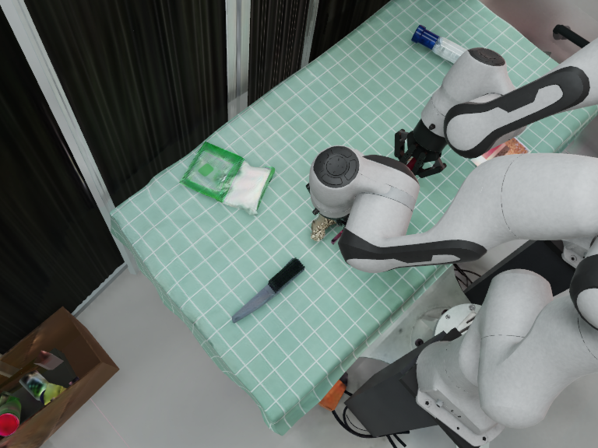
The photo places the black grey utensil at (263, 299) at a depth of 1.31 meters.
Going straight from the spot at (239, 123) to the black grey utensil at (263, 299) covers 0.46 meters.
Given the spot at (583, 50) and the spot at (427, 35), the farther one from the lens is the spot at (427, 35).
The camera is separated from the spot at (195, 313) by 1.29 meters.
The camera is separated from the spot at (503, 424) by 0.93 meters.
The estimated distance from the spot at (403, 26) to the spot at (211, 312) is 0.94 meters.
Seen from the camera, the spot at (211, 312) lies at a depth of 1.30 meters.
